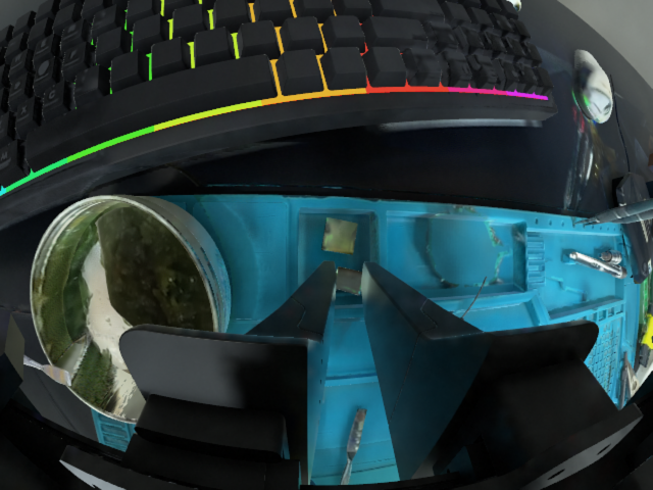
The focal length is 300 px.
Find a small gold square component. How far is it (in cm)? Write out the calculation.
Pixel: (346, 235)
Endpoints: (323, 233), (355, 239)
Size in pixels = √((355 - 323)² + (239 - 233)²) = 33 px
Actual size ≈ 1.4 cm
Depth = focal length × actual size / size in pixels = 300 × 1.4 / 33 = 12.7 cm
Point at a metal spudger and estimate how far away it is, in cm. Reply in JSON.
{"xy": [359, 423], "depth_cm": 12.4}
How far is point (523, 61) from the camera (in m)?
0.130
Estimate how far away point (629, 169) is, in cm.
19.9
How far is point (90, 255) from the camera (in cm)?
9.8
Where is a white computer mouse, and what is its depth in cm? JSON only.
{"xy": [594, 100], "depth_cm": 16.9}
